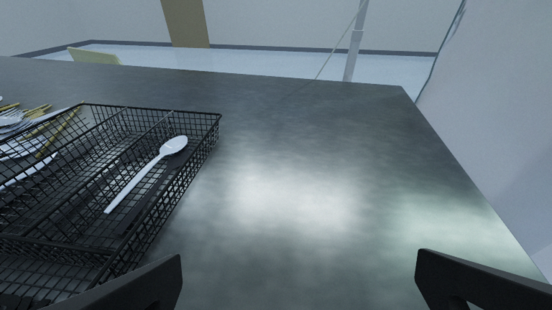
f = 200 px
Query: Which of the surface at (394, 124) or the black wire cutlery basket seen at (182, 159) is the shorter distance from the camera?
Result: the black wire cutlery basket seen at (182, 159)
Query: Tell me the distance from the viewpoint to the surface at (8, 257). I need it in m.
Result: approx. 0.194 m
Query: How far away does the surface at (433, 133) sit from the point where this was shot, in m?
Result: approx. 0.380 m
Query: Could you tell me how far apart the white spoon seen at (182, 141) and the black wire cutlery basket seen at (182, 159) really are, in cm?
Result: approx. 4.4 cm
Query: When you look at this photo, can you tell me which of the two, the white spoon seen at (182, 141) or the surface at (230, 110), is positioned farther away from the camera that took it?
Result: the surface at (230, 110)
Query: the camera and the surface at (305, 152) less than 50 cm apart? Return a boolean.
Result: true
